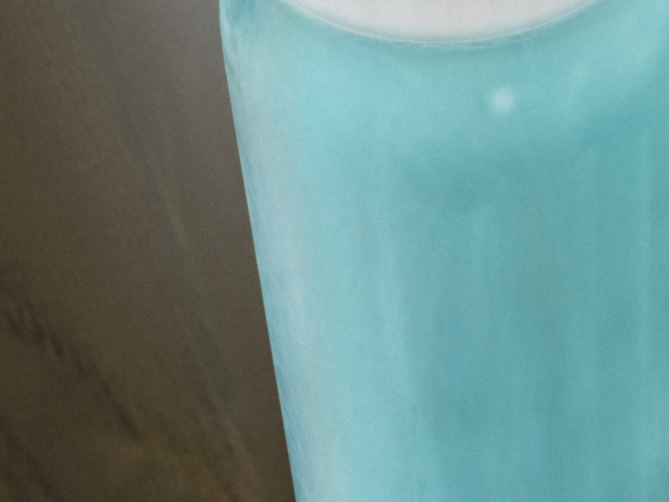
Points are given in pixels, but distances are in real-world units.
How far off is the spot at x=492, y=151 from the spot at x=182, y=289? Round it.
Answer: Straight-line distance, the spot at x=182, y=289 to the spot at x=492, y=151: 19 centimeters.
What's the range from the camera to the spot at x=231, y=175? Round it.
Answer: The spot at x=231, y=175 has a depth from the camera of 57 centimeters.
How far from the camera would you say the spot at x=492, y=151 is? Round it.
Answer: From the viewpoint of this photo, the spot at x=492, y=151 is 37 centimeters away.
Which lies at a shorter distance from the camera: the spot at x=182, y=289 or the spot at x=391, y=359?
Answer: Out of the spot at x=182, y=289 and the spot at x=391, y=359, closest to the camera is the spot at x=391, y=359.
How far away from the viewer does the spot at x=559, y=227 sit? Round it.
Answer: From where the picture was taken, the spot at x=559, y=227 is about 38 centimeters away.
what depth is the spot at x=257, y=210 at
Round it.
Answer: In camera coordinates, the spot at x=257, y=210 has a depth of 41 centimeters.
